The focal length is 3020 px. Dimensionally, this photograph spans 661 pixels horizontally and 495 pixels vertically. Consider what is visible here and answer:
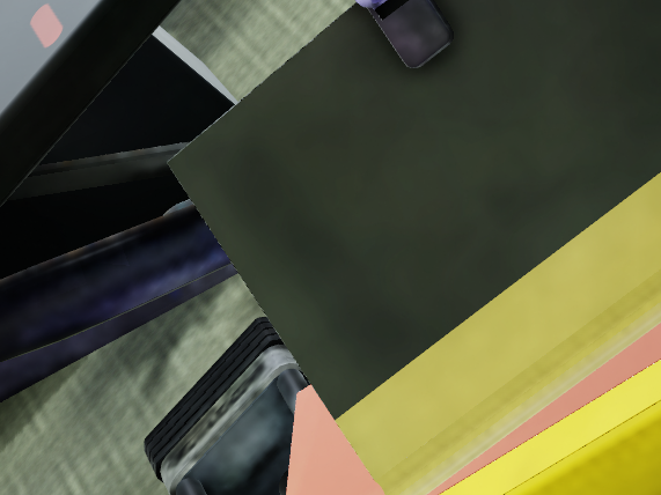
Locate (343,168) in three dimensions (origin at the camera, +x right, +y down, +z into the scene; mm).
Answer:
(5, -30, 1142)

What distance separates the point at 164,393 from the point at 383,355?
152.3cm

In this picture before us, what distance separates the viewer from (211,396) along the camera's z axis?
87.15 inches

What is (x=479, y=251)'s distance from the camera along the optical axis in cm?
111.9

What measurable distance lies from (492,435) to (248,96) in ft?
0.524

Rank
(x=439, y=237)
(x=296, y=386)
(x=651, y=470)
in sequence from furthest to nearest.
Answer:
(x=296, y=386)
(x=651, y=470)
(x=439, y=237)

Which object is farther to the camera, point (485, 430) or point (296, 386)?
point (296, 386)

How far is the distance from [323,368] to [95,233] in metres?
1.710

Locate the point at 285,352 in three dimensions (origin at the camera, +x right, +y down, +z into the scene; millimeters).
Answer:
(-33, 76, 2185)

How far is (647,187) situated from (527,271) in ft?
0.186

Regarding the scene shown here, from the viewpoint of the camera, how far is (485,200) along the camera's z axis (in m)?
1.116

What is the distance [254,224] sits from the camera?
1.162m

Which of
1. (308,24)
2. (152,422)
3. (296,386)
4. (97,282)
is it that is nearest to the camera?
(296,386)

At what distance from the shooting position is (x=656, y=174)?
1085 mm

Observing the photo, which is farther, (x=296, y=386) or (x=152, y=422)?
(x=152, y=422)

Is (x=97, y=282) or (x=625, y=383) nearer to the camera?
(x=625, y=383)

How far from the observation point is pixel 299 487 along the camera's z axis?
1367mm

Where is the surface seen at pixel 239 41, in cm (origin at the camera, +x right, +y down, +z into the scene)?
(-9.1, -20.5, 300.4)

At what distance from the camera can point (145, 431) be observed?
263.6 centimetres

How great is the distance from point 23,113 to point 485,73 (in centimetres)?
110.1

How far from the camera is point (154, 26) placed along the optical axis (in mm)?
2185

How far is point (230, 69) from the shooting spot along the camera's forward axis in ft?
9.763

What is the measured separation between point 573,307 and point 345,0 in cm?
179.4
